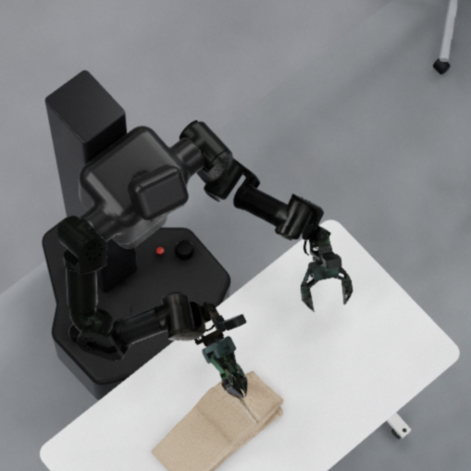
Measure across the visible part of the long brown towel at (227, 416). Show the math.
Actual size ~ 39.2 cm
Edge pixels: (166, 468), (266, 384)
Size in the image = sqrt((266 - 166)**2 + (468 - 384)**2) = 131 px
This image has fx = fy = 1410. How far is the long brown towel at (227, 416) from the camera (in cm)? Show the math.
Depth = focal length * actual size / size in the image = 1410 * 39.2 / 131 = 421.9 cm
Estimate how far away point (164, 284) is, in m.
4.876
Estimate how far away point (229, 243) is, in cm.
527.6
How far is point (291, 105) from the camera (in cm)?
547.1
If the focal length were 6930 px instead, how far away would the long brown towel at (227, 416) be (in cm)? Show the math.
Depth = focal length * actual size / size in the image = 6930 * 39.2 / 131 = 2073.7 cm
